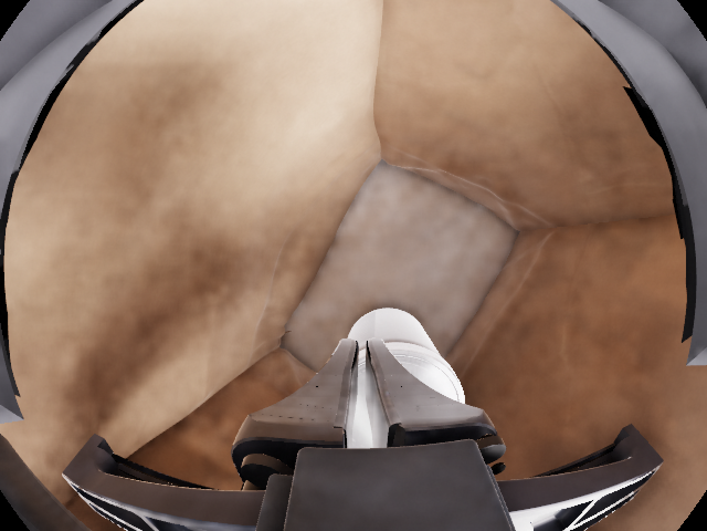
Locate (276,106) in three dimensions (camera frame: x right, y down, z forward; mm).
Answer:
(-28, -58, 92)

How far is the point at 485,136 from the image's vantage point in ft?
0.42

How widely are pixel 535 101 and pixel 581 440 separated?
0.451 feet

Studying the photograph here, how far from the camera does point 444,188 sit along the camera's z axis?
25.1 cm

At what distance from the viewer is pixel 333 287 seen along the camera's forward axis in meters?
0.26

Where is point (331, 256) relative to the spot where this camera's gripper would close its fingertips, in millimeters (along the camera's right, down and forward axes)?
(-23, -47, 139)

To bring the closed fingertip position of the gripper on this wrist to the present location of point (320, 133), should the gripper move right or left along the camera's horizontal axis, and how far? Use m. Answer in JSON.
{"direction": "left", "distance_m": 0.020}

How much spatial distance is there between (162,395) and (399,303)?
202mm

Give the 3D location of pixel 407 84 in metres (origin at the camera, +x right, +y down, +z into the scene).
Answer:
(0.026, -0.086, 0.118)

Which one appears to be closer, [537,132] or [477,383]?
[537,132]

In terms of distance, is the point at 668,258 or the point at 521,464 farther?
the point at 521,464

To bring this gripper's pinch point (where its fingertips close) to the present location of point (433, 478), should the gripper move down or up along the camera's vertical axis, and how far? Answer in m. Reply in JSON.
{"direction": "up", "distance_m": 0.016}

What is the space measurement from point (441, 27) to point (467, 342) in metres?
0.23

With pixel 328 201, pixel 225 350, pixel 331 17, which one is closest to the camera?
pixel 331 17

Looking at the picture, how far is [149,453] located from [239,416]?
6.7cm

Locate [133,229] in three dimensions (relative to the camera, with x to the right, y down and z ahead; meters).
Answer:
(-0.068, -0.011, 0.070)

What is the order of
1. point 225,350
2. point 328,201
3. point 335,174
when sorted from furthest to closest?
point 328,201 > point 335,174 > point 225,350

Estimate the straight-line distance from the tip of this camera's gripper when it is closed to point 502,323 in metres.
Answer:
0.13

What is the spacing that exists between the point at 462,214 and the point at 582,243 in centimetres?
12.4

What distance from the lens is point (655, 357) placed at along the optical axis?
0.06 metres

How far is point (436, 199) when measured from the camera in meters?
0.25

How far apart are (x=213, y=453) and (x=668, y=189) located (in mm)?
241

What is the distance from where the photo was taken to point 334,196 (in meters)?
0.22

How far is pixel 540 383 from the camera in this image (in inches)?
4.70

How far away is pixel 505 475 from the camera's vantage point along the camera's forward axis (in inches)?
3.95

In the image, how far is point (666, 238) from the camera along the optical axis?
2.82 inches

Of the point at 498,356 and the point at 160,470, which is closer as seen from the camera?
the point at 160,470
